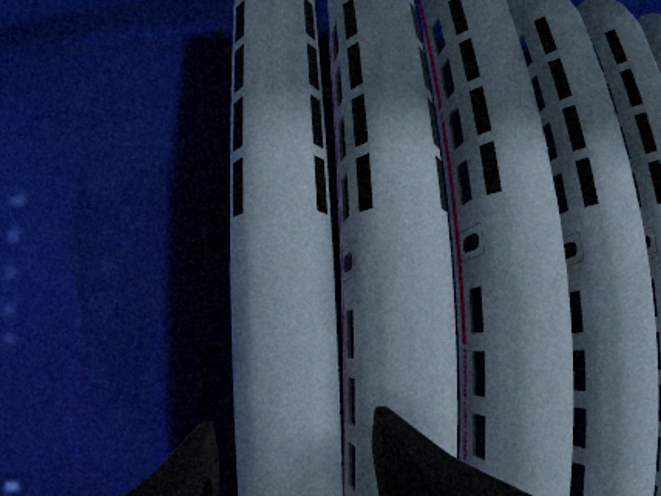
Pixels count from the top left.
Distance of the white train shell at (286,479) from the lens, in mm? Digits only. 114
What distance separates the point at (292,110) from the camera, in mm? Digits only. 137
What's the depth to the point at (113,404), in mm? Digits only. 147
